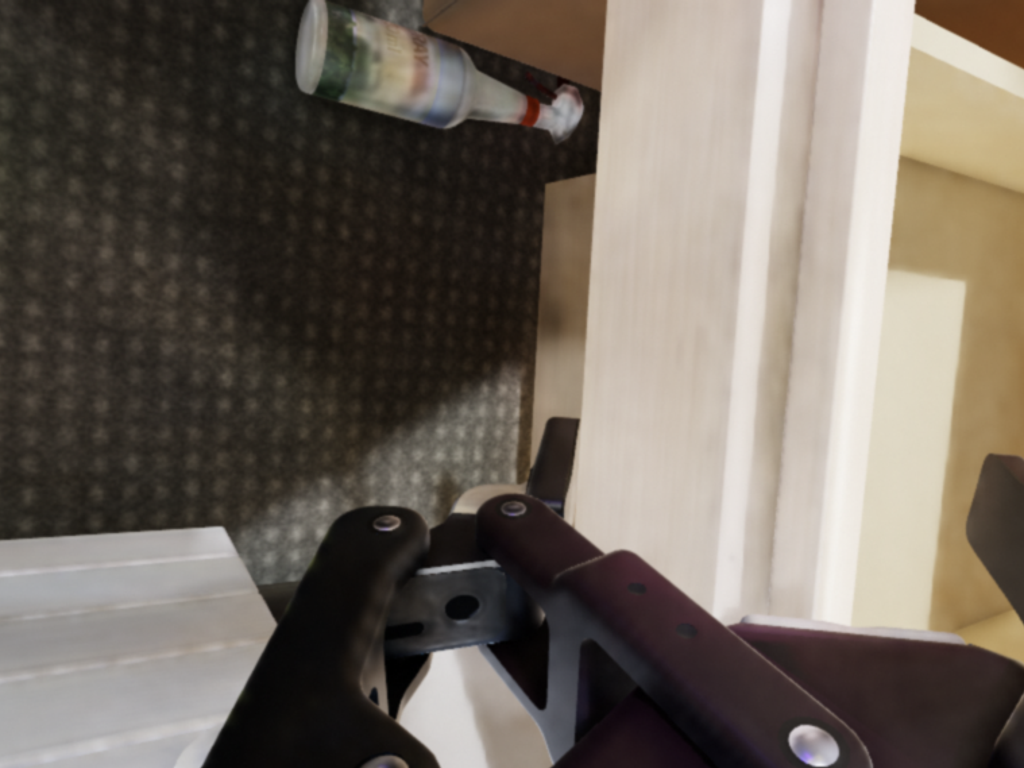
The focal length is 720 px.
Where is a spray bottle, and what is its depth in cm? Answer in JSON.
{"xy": [408, 73], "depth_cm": 70.2}
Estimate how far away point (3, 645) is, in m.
0.36
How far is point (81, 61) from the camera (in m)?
0.62
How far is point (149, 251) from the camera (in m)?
0.67
